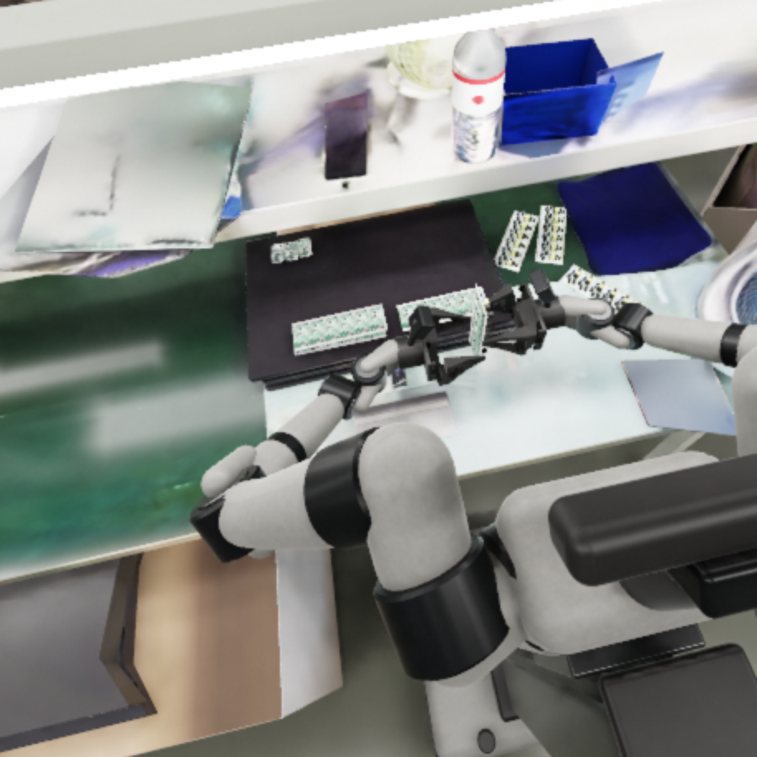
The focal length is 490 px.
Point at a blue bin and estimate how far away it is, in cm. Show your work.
Location: (549, 98)
Opposite edges: (575, 39), (585, 135)
Apparent span = sqrt((585 - 575)^2 + (135 - 39)^2) = 97 px
Physical span: about 14.7 cm
Distance = focal length * physical span / apparent span = 490 * 14.7 / 97 = 74.3 cm
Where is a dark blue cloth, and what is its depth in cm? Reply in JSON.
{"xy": [613, 229], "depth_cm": 120.0}
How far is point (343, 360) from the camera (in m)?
0.995
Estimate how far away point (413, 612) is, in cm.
34.8
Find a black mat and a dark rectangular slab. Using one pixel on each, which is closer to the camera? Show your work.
Black mat: at (320, 282), depth: about 109.4 cm
Dark rectangular slab: at (355, 161), depth: about 75.6 cm
Comparison: 75.6 < 109.4
Closer: dark rectangular slab
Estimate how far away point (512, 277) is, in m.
1.146
